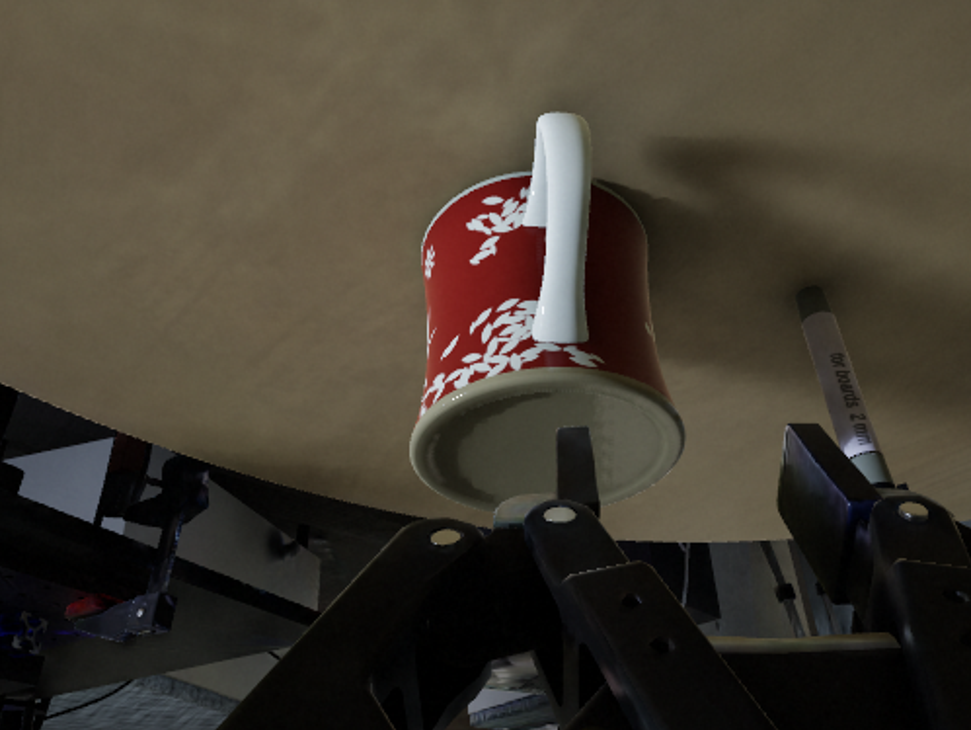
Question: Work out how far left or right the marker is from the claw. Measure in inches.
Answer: 3.5 to the right

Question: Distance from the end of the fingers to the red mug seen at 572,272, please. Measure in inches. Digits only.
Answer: 3.1

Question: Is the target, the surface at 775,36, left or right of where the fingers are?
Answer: right

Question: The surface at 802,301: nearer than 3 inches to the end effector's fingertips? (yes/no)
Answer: No

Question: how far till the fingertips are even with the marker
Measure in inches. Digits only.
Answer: 5.2

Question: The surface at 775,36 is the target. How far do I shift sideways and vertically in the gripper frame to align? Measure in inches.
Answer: 1.6 to the right, then 3.7 up

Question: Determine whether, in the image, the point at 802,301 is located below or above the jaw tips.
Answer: Above

